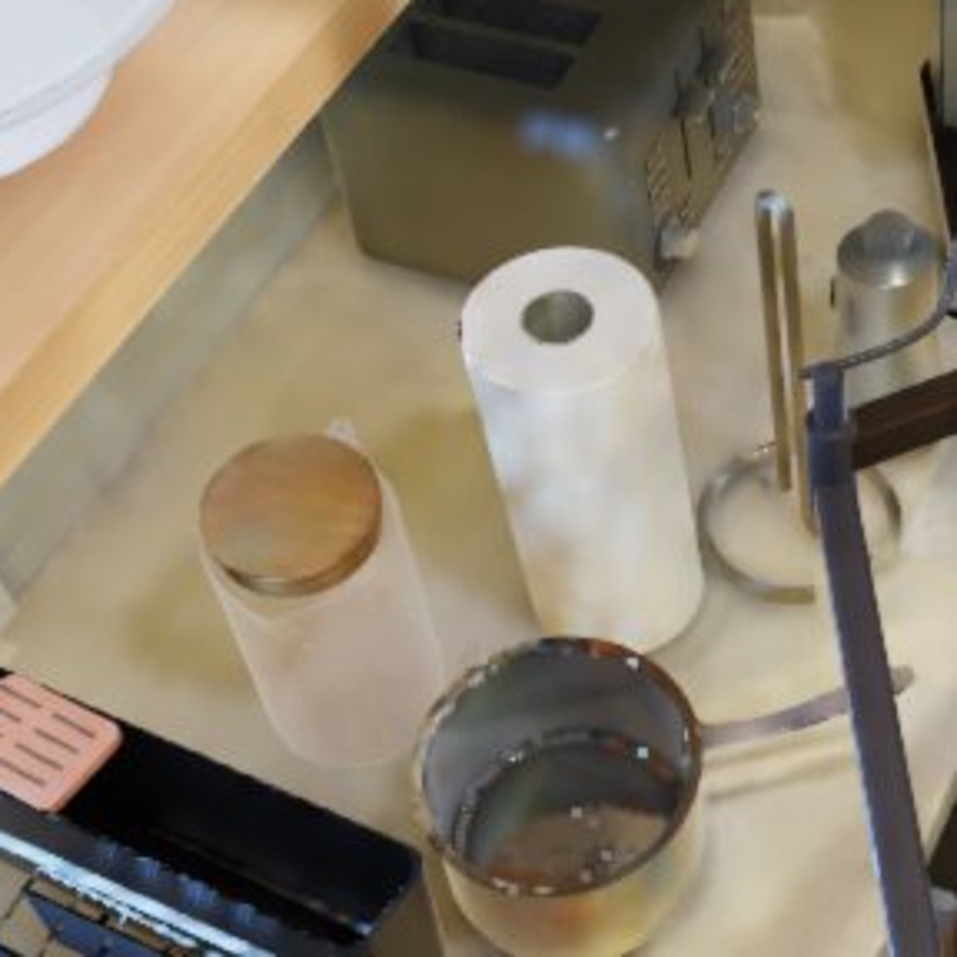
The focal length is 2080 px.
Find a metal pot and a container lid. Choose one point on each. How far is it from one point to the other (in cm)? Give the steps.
Metal pot: pixel (616, 849), depth: about 127.4 cm
Container lid: pixel (267, 533), depth: about 121.7 cm
Gap across the image: about 28.5 cm
Depth gap = 127.4 - 121.7 = 5.7 cm
Distance = sqrt(gap across the image^2 + depth gap^2) = sqrt(28.5^2 + 5.7^2) = 29.1 cm
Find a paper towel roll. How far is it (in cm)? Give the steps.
Pixel: (573, 340)
Edge pixels: (498, 475), (677, 430)
Apparent span = sqrt((677 - 498)^2 + (475 - 430)^2) = 185 px
Actual span: about 11.2 cm
Distance from the camera = focal length * actual span / apparent span = 2080 * 11.2 / 185 = 125.9 cm
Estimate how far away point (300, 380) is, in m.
1.571
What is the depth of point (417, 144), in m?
1.513
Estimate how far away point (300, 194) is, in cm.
164.9
